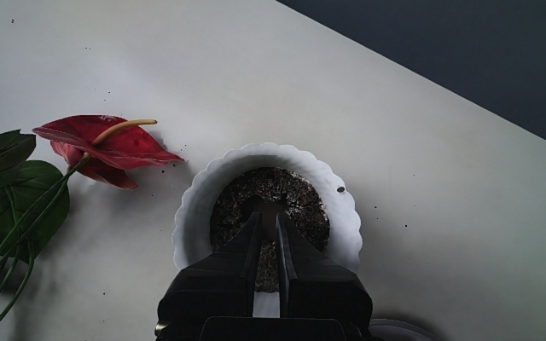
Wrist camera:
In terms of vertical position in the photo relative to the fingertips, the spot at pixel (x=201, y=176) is further up.
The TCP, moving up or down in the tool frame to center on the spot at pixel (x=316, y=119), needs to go 67 mm up.
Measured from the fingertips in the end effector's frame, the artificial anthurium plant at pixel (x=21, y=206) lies 246 mm to the left, 14 mm down and 51 mm forward.
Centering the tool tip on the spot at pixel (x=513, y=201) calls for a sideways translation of 286 mm to the right.
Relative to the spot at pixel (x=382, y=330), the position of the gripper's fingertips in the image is higher.
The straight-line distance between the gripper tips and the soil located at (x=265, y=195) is 32 mm.
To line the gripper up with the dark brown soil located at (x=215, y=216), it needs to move 46 mm to the left.
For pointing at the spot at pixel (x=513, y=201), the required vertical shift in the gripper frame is down.
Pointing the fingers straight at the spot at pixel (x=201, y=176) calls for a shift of 46 mm to the left and 32 mm up.
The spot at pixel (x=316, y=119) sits 147 mm from the gripper's fingertips.
